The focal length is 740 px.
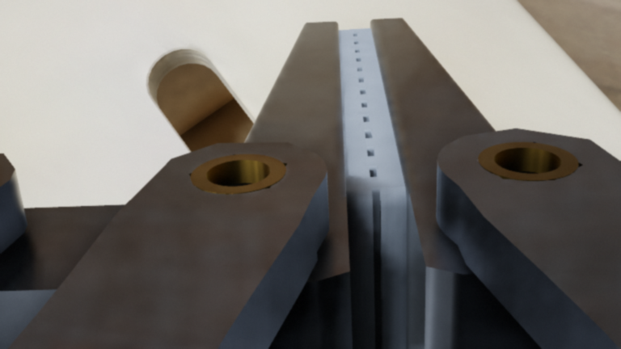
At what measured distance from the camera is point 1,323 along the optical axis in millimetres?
45

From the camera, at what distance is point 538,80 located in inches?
6.61

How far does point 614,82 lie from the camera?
0.28 meters

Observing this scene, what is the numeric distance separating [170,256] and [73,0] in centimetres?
15.7

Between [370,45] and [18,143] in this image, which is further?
[18,143]

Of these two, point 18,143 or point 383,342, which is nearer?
point 383,342

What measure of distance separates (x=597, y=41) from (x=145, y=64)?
0.19m

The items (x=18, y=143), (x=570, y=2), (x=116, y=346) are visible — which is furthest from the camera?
(x=570, y=2)

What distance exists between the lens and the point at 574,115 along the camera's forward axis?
0.17m

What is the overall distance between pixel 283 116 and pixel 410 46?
0.089 feet

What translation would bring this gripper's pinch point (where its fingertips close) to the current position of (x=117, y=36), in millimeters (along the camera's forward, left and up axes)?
(69, 52, 23)

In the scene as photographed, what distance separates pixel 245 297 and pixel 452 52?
0.478 ft

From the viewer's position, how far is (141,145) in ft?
0.55

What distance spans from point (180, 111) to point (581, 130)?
140mm

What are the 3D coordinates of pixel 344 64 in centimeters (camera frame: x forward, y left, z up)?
(8.7, -0.4, 1.3)

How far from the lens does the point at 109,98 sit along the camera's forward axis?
171mm

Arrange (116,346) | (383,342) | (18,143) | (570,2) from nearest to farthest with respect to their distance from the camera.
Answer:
(116,346) < (383,342) < (18,143) < (570,2)

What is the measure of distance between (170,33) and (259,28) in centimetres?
2.1

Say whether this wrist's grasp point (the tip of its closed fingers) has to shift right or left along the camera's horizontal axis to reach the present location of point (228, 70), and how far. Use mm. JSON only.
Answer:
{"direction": "left", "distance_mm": 26}

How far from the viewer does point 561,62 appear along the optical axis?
169 mm

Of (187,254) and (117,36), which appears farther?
(117,36)

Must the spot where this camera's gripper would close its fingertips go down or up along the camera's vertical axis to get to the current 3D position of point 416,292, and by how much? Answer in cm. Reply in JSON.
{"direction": "down", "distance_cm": 1.8}

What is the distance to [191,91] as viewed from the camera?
0.815 ft

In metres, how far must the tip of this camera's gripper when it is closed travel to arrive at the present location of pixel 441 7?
0.08

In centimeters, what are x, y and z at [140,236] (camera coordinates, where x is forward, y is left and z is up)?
(3.9, 0.9, -0.3)

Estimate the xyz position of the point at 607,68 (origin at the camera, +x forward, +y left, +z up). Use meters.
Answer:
(0.286, -0.115, 0.041)

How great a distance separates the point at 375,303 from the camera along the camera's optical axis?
0.198 ft
